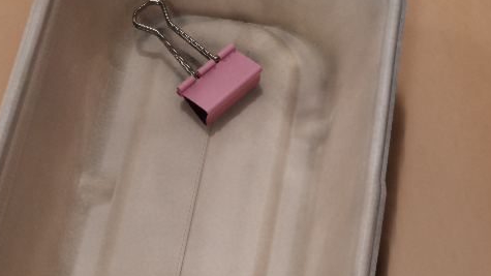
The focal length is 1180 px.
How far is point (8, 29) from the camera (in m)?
0.43
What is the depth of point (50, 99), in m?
0.37
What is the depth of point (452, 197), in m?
0.39
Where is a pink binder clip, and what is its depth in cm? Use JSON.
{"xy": [212, 81], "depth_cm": 40.1}
